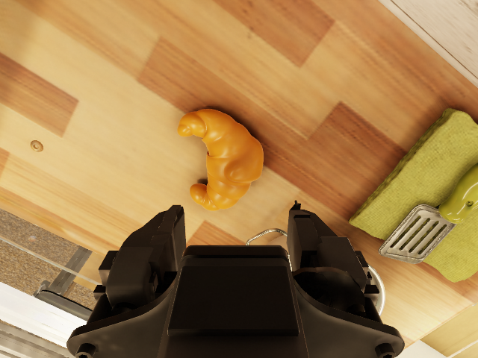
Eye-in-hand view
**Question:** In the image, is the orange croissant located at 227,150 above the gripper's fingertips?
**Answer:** Yes.

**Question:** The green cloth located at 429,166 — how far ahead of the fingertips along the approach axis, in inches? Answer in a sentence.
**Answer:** In the pointing direction, the distance still to close between the jaws and the green cloth located at 429,166 is 1.7 in.

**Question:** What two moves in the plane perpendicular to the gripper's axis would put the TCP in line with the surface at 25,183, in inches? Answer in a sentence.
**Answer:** The alignment correction needed for the surface at 25,183 in gripper coordinates is 5.8 in left and 0.6 in down.

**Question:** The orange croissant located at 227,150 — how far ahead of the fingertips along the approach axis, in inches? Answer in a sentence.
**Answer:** In the pointing direction, the distance still to close between the jaws and the orange croissant located at 227,150 is 1.5 in.

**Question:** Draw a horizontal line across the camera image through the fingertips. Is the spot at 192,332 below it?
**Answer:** Yes.

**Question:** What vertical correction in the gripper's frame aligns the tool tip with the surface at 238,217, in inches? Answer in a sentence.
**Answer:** For the arm to point straight at the surface at 238,217, its up/down shift in gripper coordinates is 1.5 in down.

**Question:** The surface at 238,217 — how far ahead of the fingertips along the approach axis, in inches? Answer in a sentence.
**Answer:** In the pointing direction, the distance still to close between the jaws and the surface at 238,217 is 2.3 in.

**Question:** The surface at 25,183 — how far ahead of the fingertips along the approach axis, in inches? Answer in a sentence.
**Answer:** In the pointing direction, the distance still to close between the jaws and the surface at 25,183 is 2.6 in.

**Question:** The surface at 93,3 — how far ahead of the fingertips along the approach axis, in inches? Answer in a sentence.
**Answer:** In the pointing direction, the distance still to close between the jaws and the surface at 93,3 is 2.5 in.

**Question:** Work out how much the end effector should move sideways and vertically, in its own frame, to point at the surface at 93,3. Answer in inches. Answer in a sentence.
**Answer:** The in-plane displacement from the gripper axis to the surface at 93,3 amounts to 3.0 in left and 3.7 in up.

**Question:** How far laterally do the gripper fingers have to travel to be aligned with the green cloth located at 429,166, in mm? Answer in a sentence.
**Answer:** To line the gripper up with the green cloth located at 429,166, it needs to move 115 mm right.

